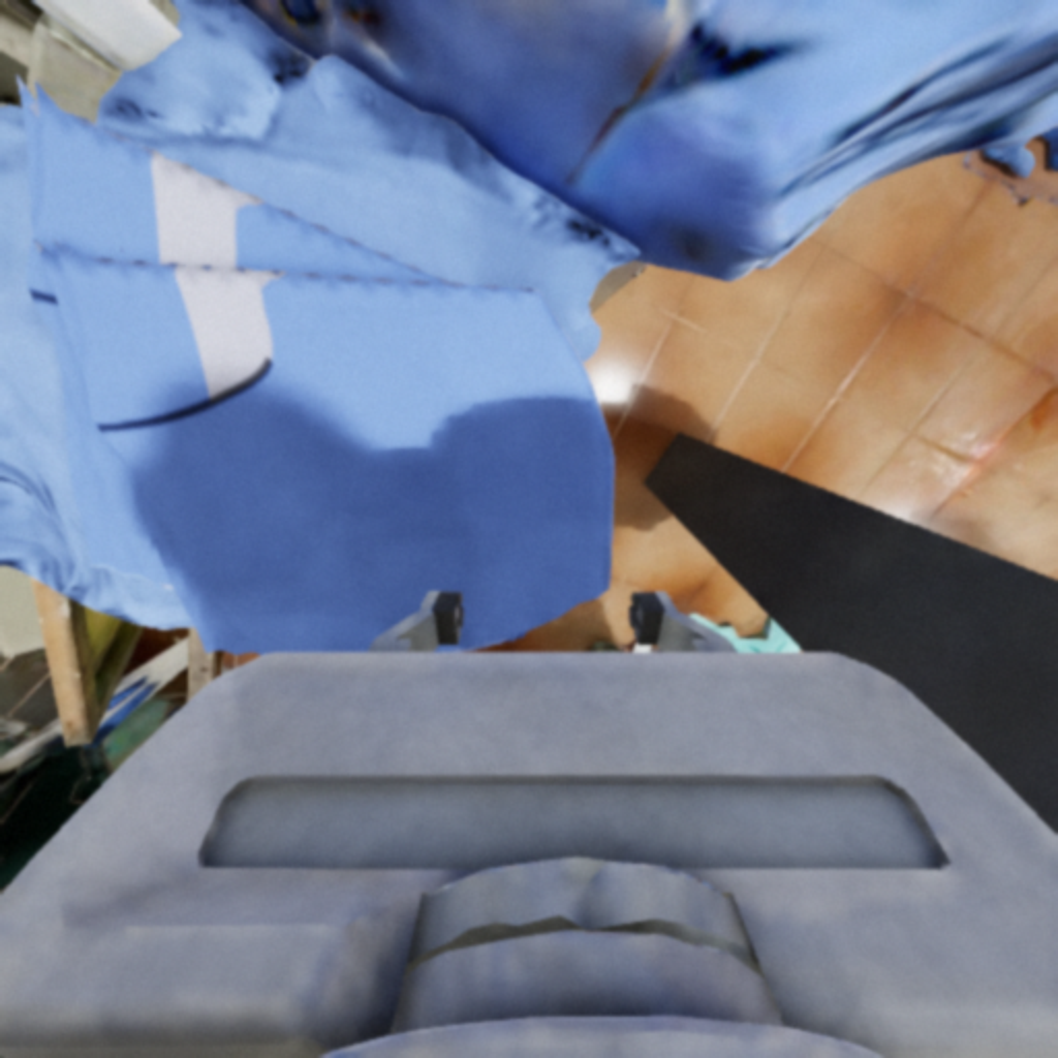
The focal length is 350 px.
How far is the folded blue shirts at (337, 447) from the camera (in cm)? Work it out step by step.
Real size ≈ 36.3 cm
Edge pixels: (114, 447), (611, 447)
Size in pixels = 611 - 114 = 497 px
Depth = focal length · real size / size in pixels = 350 · 36.3 / 497 = 25.6 cm
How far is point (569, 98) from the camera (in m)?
0.155
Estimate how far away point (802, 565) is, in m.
0.368
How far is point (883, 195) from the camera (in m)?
0.627
